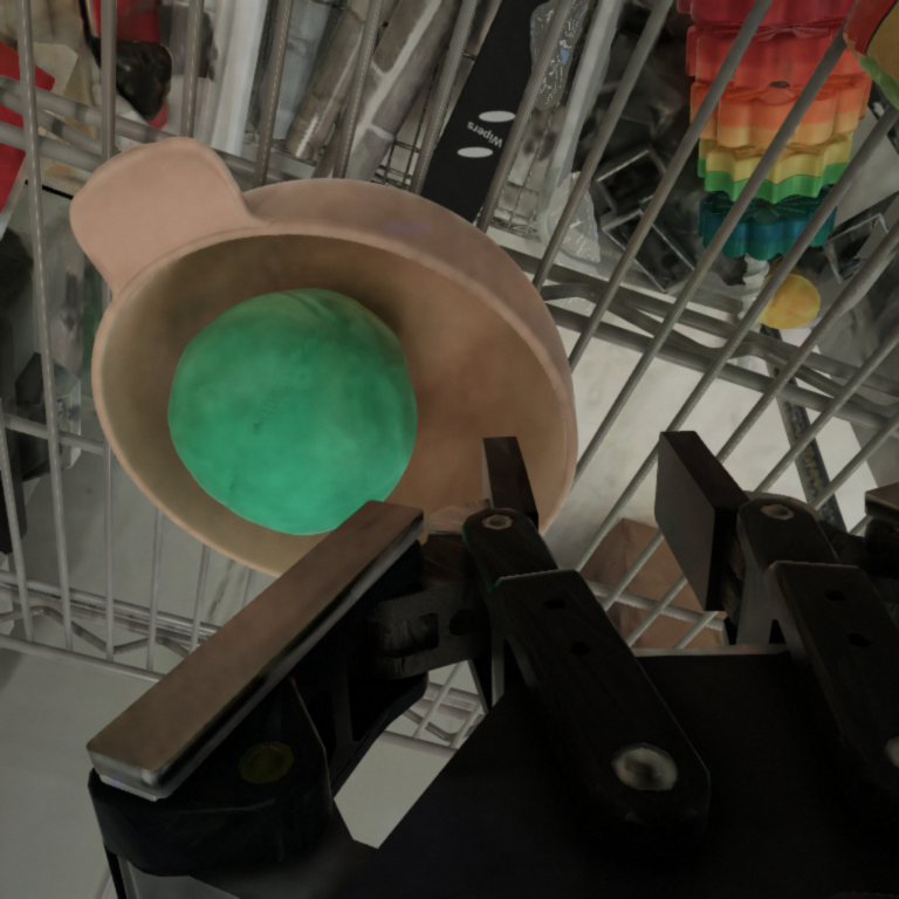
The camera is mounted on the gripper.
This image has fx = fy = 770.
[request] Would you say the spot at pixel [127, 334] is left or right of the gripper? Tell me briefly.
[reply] My answer: left.
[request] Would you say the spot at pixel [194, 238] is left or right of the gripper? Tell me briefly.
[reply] My answer: left.
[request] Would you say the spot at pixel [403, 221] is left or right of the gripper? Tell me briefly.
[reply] My answer: left.
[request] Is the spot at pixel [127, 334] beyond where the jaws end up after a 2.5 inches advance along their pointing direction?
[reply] nope
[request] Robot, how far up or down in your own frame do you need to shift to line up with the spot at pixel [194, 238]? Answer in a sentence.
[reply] Nudge it 2.0 inches up.
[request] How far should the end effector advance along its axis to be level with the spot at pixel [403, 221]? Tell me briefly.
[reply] 0.4 inches in the pointing direction.
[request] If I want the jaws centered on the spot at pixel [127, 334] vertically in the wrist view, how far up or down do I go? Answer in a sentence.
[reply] Shift 0.9 inches up to line up.
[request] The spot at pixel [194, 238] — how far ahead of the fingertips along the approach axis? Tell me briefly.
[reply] Roughly 0.2 inches.
